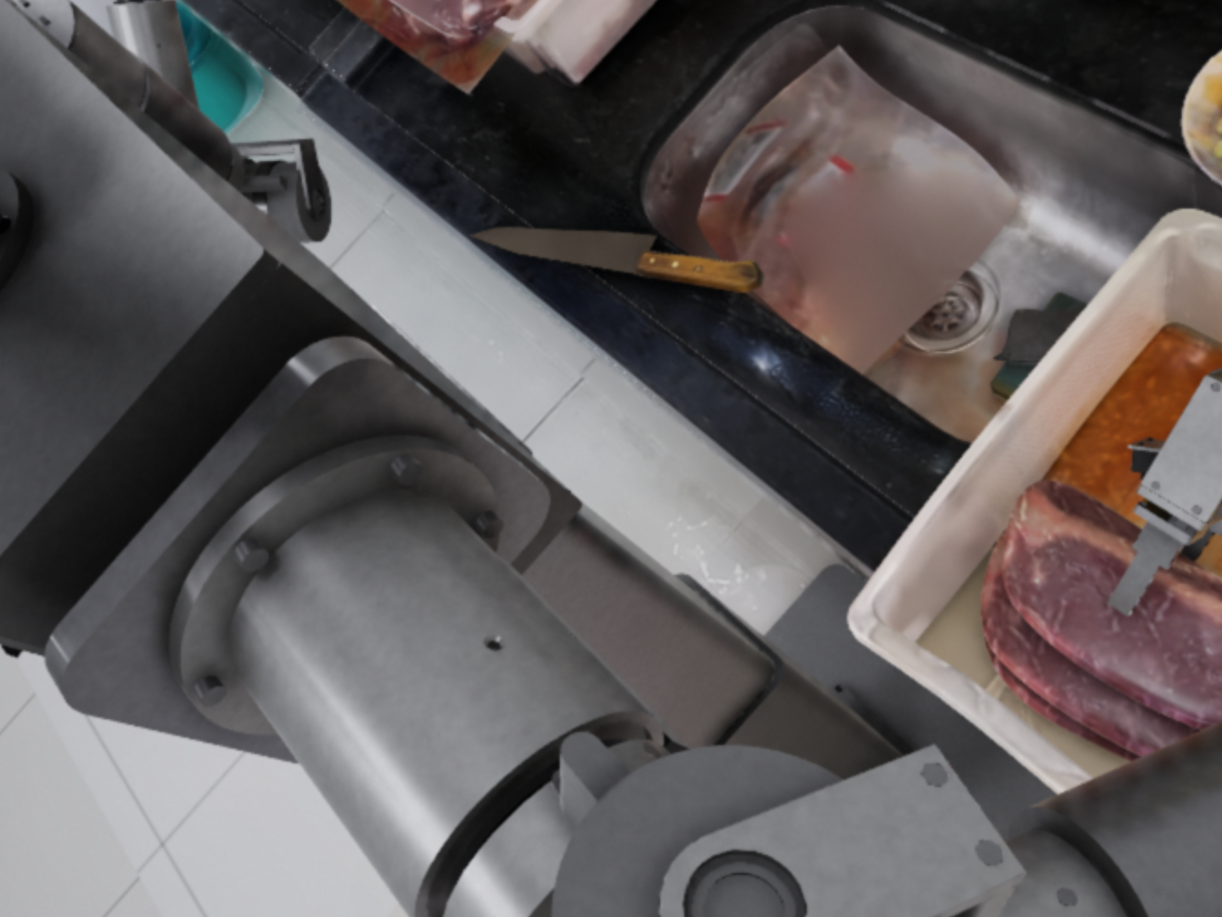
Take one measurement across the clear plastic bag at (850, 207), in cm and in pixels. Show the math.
True size ≈ 28.1 cm
Edge pixels: (752, 118), (945, 294)
Apparent size = √((945 − 752)² + (294 − 118)²) = 261 px
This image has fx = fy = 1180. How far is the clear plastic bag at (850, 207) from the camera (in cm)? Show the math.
Depth = focal length × true size ÷ apparent size = 1180 × 28.1 ÷ 261 = 127.0 cm
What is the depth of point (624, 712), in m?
0.38
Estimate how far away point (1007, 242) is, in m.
1.23
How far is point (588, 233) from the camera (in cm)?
118.9
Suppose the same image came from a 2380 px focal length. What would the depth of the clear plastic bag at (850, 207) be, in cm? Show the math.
Depth = focal length × true size ÷ apparent size = 2380 × 28.1 ÷ 261 = 256.2 cm
